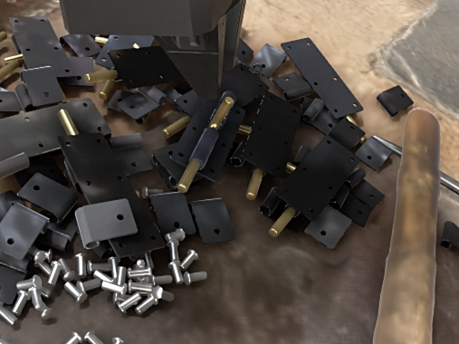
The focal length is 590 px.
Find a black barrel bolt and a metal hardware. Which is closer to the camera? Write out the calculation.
Black barrel bolt: pixel (279, 126), depth ≈ 38.0 cm
Metal hardware: pixel (221, 111), depth ≈ 33.6 cm
Compare the depths: 33.6 < 38.0
Closer: metal hardware
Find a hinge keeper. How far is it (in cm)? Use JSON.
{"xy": [170, 210], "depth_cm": 30.4}
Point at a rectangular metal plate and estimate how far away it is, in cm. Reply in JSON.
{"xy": [308, 63], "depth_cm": 43.3}
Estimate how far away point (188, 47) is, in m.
0.284
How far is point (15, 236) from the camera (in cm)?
25.0
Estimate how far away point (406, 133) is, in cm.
40.8
